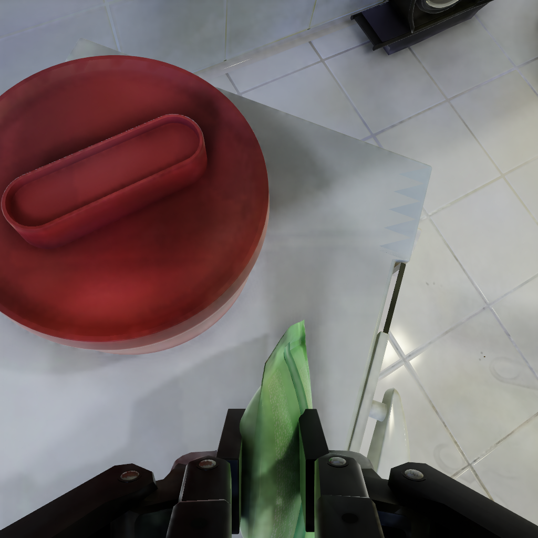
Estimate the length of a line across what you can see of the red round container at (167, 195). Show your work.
Real size ≈ 12.2 cm
Opposite edges: (134, 56), (134, 354)
Size in pixels = 354 − 56 = 298 px
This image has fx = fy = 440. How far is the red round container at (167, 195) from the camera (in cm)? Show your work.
Distance from the camera = focal length × real size ÷ size in pixels = 440 × 12.2 ÷ 298 = 18.0 cm
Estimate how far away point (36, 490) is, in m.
0.187
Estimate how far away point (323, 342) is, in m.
0.221
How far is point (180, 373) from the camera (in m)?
0.208
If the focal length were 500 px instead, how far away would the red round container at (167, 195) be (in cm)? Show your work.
Distance from the camera = focal length × real size ÷ size in pixels = 500 × 12.2 ÷ 298 = 20.5 cm
